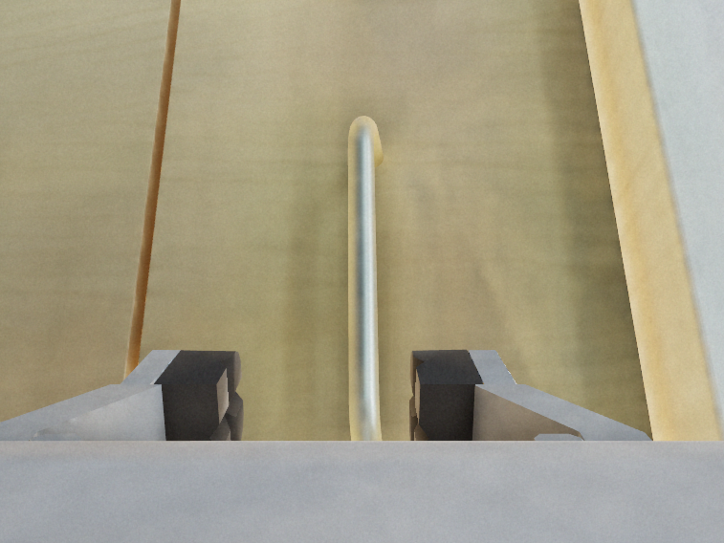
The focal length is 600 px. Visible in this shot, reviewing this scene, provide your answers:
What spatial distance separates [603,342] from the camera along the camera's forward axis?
0.173m

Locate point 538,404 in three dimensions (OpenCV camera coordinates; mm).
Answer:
(24, 18, 81)

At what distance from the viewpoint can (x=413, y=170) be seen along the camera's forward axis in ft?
0.659

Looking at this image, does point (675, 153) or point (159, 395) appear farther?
point (675, 153)

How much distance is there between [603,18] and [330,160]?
105 millimetres

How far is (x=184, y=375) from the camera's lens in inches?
3.63

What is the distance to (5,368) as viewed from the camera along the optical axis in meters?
0.198

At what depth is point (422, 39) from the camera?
0.218 m

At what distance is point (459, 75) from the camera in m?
0.211

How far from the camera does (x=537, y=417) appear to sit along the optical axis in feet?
0.256

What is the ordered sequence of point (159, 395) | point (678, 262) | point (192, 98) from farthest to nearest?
point (192, 98)
point (678, 262)
point (159, 395)

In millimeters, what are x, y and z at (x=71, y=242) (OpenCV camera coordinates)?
(-102, -10, 210)

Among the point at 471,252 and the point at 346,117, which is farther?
the point at 346,117

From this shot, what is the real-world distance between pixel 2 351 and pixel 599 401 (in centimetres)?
18.9

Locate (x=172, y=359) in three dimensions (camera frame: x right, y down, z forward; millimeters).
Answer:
(-31, 14, 98)

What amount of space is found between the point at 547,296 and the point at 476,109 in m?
0.070

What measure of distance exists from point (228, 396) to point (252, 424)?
8.8 cm

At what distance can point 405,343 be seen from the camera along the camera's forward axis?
0.182 metres

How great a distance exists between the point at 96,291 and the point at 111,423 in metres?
0.134

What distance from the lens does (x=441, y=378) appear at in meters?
0.091

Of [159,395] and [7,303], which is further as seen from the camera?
[7,303]

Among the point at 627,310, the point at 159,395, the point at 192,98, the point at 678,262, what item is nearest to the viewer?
the point at 159,395

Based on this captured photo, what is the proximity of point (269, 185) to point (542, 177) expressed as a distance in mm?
91
